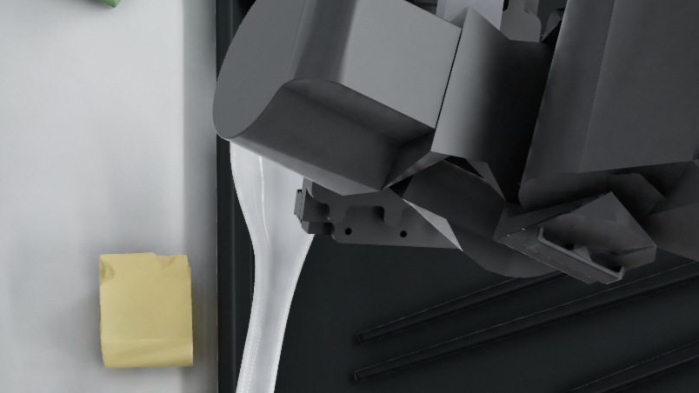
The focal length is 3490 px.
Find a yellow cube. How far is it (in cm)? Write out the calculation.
Position in the image: (163, 328)
Edges: (100, 310), (191, 308)
Span in the image = sqrt((191 - 100)**2 + (310 - 308)**2) = 91 px
Real span ~ 3.3 cm
Distance from the camera = focal length * real span / span in the image = 3490 * 3.3 / 91 = 126.6 cm
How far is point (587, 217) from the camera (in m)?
1.021
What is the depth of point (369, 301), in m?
1.322
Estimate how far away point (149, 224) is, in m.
1.334
